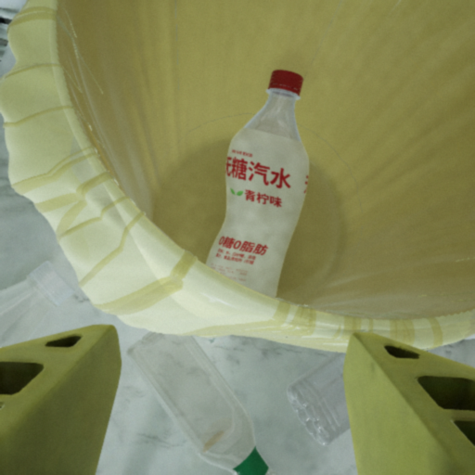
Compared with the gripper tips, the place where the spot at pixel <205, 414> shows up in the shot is lower.
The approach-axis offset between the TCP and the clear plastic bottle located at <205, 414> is 153 millimetres.
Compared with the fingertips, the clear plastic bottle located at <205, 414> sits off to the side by 28 millimetres left.
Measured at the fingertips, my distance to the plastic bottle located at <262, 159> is 291 millimetres.
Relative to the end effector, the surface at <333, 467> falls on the right.
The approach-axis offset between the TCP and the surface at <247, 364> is 225 millimetres.
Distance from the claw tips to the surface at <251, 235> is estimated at 284 millimetres.
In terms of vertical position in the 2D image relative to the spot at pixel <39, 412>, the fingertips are further up.
